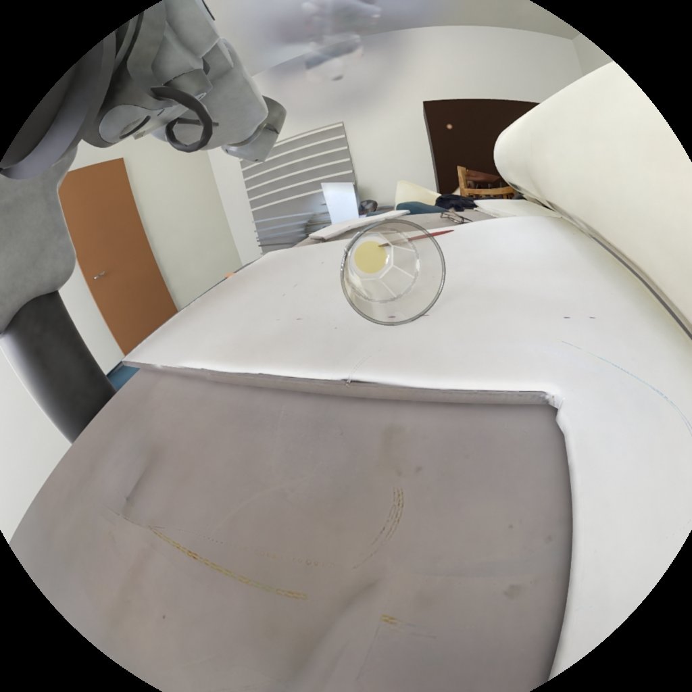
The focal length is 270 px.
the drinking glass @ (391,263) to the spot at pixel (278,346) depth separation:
6.5 cm
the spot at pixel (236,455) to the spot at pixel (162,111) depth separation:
8.5 cm
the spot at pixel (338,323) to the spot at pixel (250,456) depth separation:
9.5 cm
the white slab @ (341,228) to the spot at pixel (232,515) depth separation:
55.4 cm
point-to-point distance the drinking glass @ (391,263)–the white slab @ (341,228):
43.5 cm
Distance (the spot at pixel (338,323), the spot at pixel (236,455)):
14.6 cm
